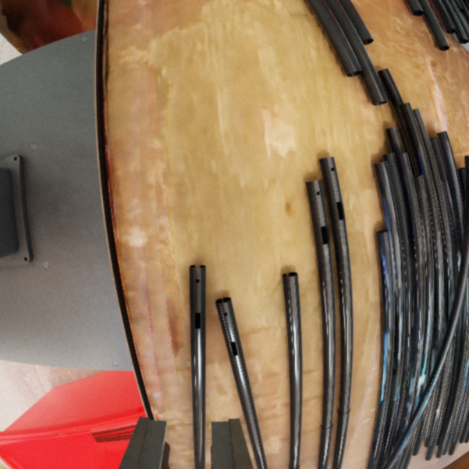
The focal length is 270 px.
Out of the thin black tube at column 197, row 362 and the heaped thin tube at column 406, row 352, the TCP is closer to the thin black tube.
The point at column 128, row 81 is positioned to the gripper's left.
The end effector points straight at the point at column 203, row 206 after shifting 6 millimetres to the right and 98 millimetres up.
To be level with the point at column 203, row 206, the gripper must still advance 61 millimetres.
